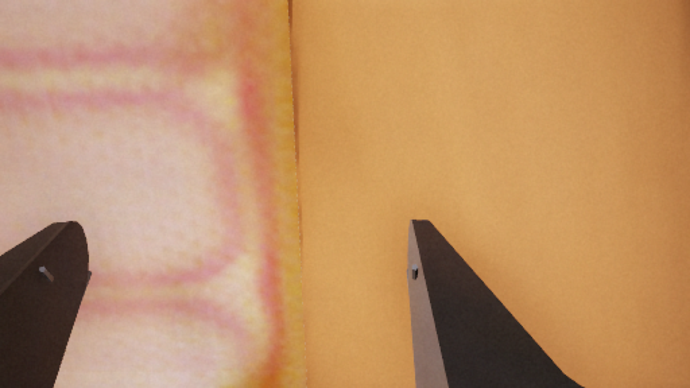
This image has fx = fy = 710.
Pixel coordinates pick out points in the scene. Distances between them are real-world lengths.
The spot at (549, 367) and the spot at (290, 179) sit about 44 millimeters from each other.
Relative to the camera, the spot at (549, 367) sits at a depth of 43 millimeters.
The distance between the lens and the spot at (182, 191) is 82 millimeters.
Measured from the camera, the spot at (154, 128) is 78 millimeters away.
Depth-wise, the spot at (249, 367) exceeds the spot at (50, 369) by 34 millimeters.
